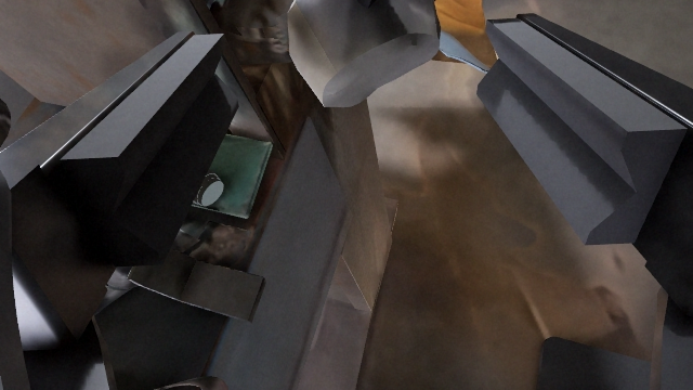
**From where this photo was taken, how far away is the grey metal bar near (x=185, y=274) (millimetres)?**
~365mm

**The grey metal bar near (x=185, y=274) is how far from the spot at (x=184, y=51) (millimetres)?**
~310mm

**Estimate depth: the spot at (x=352, y=238). (Unit: millimetres)**
~762mm

**Which lies at a shorter distance from the camera: the spot at (x=184, y=51) or the spot at (x=217, y=17)?**
the spot at (x=184, y=51)

**Say how much deeper the spot at (x=299, y=115) sits than the spot at (x=146, y=125). (Unit: millimetres)**
~375mm

**Which one's nearer, the spot at (x=141, y=235) or the spot at (x=347, y=275)?**
the spot at (x=141, y=235)

**Judging from the image, how far is the spot at (x=141, y=235) from the spot at (x=146, y=125) (millimetres)?**
~16mm

